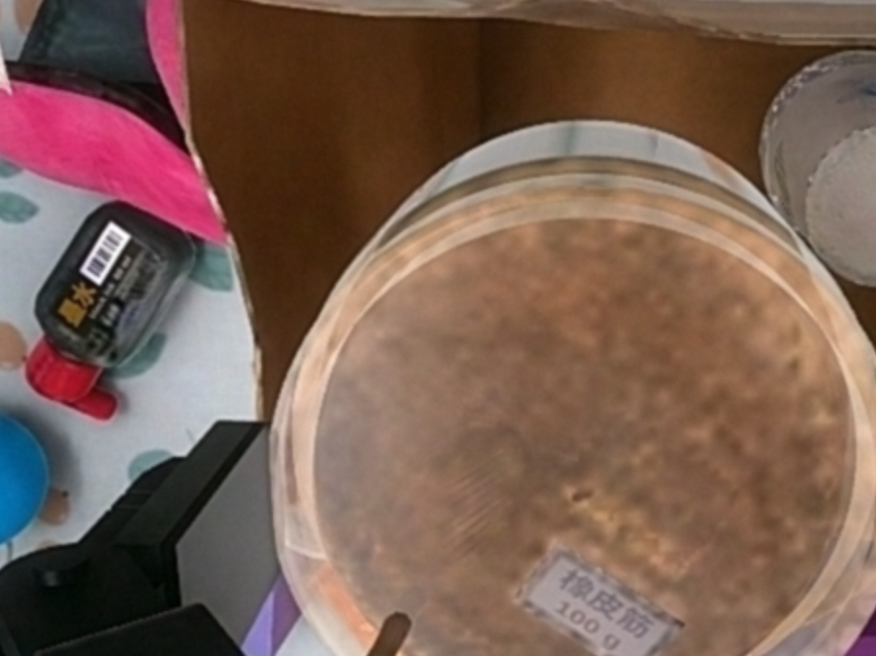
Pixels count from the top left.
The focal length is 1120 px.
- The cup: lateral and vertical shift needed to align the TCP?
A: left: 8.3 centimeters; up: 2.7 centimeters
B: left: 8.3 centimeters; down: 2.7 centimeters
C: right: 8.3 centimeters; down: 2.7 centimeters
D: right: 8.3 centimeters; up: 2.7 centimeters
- D
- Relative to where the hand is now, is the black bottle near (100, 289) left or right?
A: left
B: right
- A
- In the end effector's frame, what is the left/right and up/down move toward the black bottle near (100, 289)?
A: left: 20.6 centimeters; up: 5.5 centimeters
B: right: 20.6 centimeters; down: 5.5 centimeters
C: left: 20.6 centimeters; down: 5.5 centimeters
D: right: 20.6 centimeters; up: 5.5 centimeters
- C
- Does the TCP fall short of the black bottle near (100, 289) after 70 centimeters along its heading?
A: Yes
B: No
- B
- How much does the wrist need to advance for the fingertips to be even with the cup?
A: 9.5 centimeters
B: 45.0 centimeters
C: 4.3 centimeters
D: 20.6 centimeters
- D
